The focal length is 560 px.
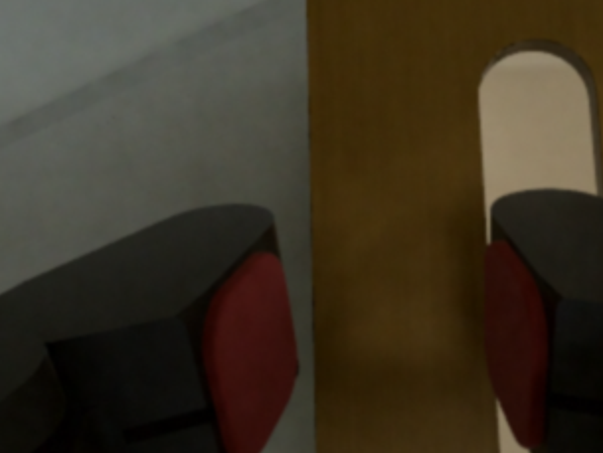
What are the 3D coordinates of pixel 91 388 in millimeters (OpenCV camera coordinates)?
(-29, 24, 89)

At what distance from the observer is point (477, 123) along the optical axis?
14.3 cm

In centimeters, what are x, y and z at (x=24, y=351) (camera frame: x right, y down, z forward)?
(-3.5, 1.6, 8.1)

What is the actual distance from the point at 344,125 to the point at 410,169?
21mm

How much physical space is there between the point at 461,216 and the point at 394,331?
0.113 ft

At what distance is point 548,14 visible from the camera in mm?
143

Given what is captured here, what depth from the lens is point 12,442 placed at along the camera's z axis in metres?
0.072

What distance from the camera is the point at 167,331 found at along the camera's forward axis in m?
0.087

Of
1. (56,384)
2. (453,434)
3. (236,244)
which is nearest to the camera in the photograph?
(56,384)

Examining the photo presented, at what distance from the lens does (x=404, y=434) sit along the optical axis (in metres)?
0.136

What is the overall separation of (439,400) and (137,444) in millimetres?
73

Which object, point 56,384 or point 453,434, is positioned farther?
point 453,434

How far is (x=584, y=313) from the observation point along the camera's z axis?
0.073 meters

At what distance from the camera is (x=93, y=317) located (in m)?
0.090

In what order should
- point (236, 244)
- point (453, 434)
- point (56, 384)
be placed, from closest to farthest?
point (56, 384)
point (236, 244)
point (453, 434)

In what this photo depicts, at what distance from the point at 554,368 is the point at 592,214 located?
0.036m

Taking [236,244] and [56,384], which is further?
[236,244]

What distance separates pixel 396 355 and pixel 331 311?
0.020 m

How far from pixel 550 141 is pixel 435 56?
0.358 feet

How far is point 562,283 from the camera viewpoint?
0.078 m

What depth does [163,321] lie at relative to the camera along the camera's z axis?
87 millimetres

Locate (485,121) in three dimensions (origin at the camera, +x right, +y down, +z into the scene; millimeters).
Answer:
(82, -47, 237)
